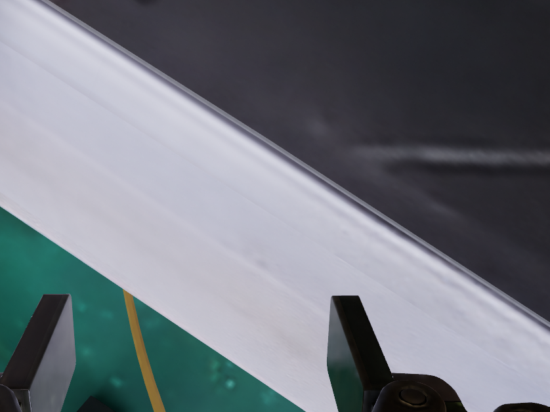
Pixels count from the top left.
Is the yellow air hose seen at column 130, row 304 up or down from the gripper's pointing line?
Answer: Down
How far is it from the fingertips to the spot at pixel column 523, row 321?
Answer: About 13.2 cm
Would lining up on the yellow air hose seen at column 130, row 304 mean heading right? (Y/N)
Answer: N
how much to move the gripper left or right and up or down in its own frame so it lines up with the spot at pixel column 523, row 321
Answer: 11.3 cm to the right and 3.7 cm down
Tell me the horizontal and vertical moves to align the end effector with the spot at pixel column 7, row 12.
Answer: 7.8 cm to the left and 6.5 cm up
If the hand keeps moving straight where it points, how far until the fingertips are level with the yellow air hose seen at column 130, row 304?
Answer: About 37.3 cm
